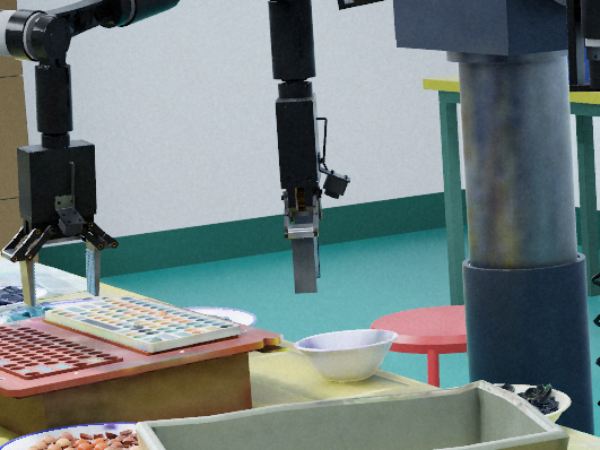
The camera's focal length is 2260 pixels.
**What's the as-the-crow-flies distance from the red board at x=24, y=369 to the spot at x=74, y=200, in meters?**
0.5 m

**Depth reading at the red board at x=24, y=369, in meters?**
2.5 m

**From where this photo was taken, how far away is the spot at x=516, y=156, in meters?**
2.8 m

